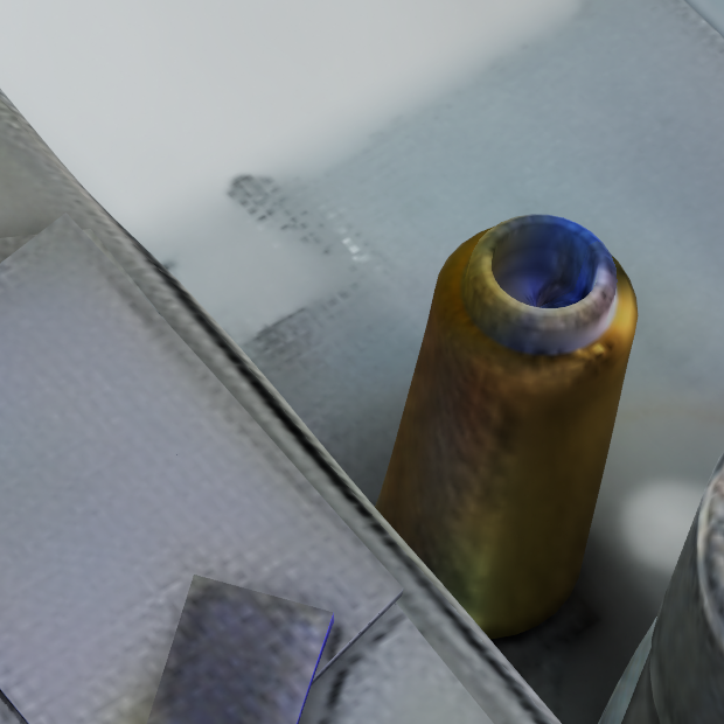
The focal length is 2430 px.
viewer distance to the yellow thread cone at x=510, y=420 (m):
0.475
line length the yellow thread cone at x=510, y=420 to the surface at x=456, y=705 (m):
0.178
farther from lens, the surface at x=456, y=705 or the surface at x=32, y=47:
surface at x=32, y=47
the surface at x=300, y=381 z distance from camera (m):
0.579
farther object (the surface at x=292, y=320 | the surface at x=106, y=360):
surface at x=292, y=320
